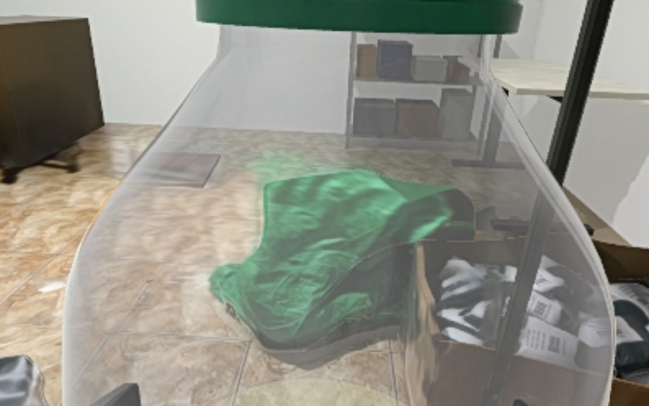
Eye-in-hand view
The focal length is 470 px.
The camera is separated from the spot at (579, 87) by 71.4 cm.
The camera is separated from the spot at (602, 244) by 150.6 cm.
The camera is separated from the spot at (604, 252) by 151.5 cm.
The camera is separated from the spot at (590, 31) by 68.3 cm.
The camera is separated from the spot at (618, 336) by 112.2 cm.
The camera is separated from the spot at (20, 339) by 152.8 cm.
